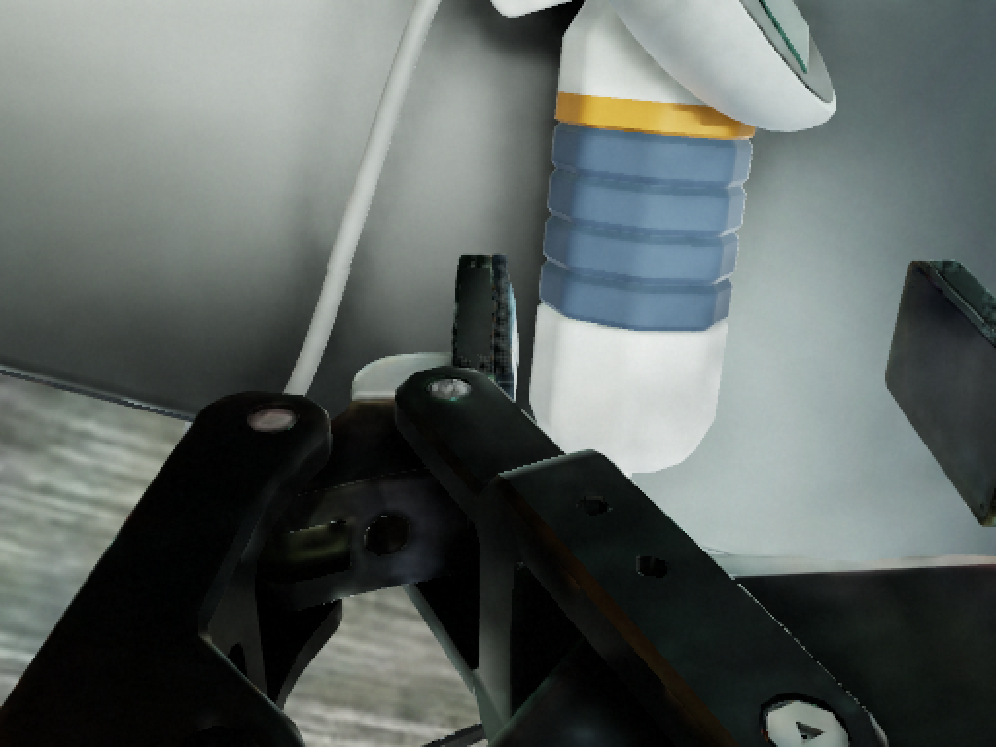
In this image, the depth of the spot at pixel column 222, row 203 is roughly 19 cm.
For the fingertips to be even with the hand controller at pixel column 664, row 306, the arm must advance 1 cm.
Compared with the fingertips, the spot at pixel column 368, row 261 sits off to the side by 5 cm to the left.
